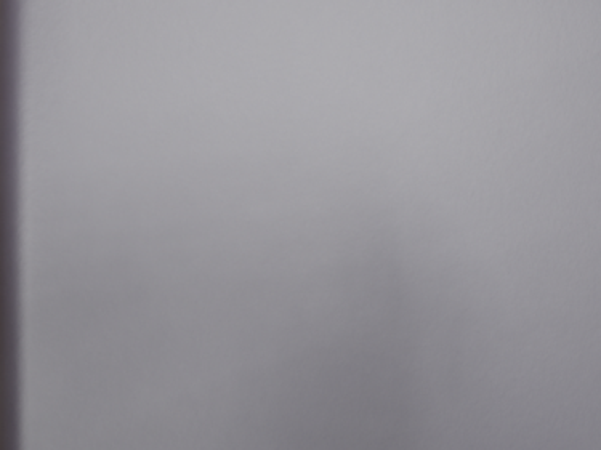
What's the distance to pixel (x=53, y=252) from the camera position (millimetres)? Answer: about 90 millimetres
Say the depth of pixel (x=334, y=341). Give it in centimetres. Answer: about 9.9 centimetres
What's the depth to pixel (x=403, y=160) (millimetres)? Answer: about 102 millimetres
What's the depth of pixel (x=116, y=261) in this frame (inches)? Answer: about 3.6 inches
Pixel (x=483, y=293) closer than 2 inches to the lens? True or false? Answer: false
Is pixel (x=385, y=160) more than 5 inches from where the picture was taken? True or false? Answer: false
